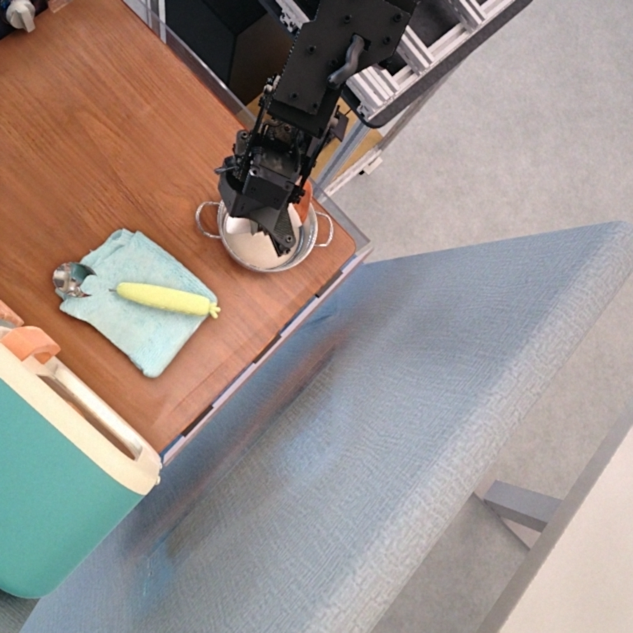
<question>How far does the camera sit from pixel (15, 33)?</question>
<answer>~48.8 cm</answer>
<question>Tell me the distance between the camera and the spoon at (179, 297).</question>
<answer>~47.6 cm</answer>
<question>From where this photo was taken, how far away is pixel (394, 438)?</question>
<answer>~37.1 cm</answer>
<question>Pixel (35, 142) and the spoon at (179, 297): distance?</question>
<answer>~20.3 cm</answer>
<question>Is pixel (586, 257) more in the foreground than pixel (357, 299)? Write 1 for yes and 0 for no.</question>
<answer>1</answer>
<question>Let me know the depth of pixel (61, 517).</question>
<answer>~31.0 cm</answer>
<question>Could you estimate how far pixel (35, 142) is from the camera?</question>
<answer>~48.1 cm</answer>
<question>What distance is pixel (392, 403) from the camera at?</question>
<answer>~40.9 cm</answer>
